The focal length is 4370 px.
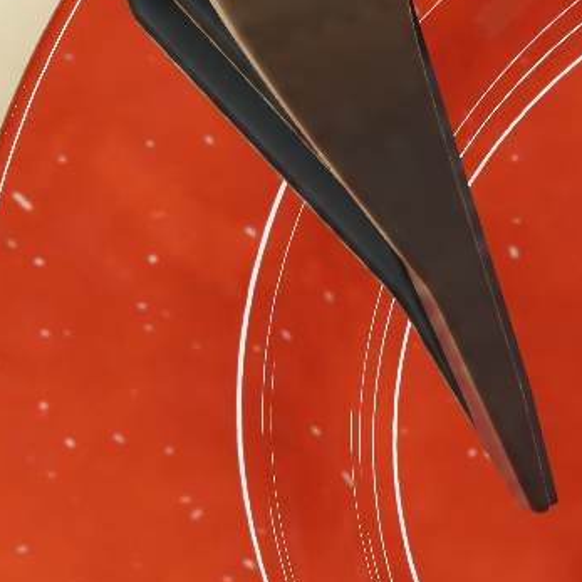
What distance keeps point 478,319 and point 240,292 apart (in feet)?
0.259

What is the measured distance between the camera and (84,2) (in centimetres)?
55.3

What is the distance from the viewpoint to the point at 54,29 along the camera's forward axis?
552 millimetres

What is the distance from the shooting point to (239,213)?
54.6 cm

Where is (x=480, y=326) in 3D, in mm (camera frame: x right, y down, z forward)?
(20, 4, 468)

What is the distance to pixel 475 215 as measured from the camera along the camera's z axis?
18.05 inches

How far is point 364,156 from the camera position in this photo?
448 mm

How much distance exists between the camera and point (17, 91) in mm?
548

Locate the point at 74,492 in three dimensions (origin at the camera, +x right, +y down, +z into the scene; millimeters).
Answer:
(-26, 24, 523)

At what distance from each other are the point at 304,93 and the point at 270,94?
0.117 feet

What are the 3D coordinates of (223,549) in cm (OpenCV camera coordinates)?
(-0.8, 3.1, 52.4)

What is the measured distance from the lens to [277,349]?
1.772 feet

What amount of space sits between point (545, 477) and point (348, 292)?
0.233 ft

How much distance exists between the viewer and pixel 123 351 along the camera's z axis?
534 mm

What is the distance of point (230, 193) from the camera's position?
547 mm

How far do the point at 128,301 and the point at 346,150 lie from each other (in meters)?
0.096

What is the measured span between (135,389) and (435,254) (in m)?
0.082
